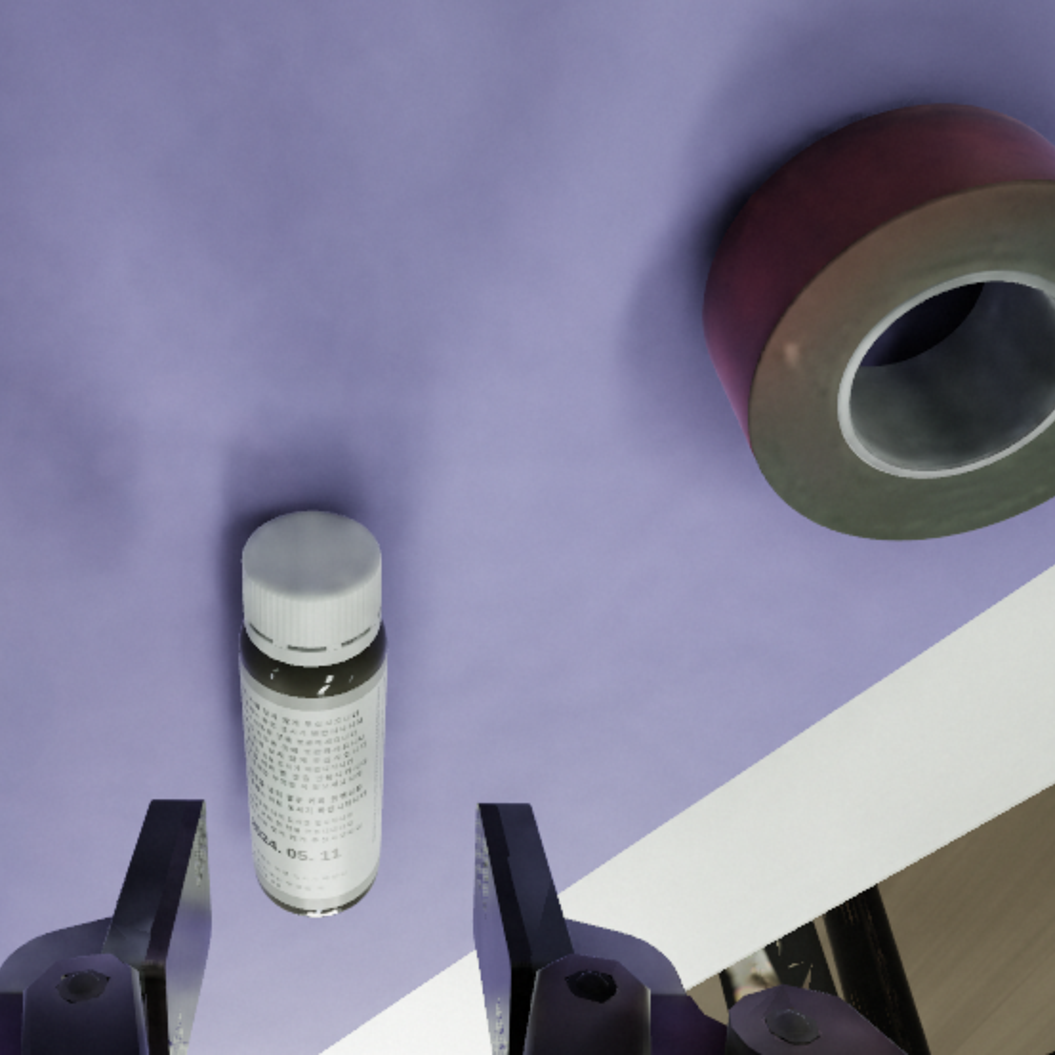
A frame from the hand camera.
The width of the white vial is 2.3 cm.
